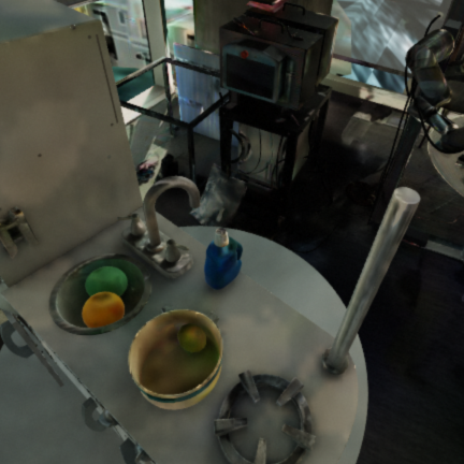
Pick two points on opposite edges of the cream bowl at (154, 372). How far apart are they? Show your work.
Actual span ≈ 13.0 cm
Edges: (175, 310), (175, 408)
Span in the image = 408 − 310 = 98 px
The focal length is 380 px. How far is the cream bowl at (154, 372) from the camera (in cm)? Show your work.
Distance = focal length × actual span ÷ span in the image = 380 × 13.0 ÷ 98 = 50.4 cm
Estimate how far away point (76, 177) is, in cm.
65.7
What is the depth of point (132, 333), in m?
0.61
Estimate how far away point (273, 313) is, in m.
0.66
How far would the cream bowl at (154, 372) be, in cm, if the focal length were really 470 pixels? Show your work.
Distance = focal length × actual span ÷ span in the image = 470 × 13.0 ÷ 98 = 62.3 cm
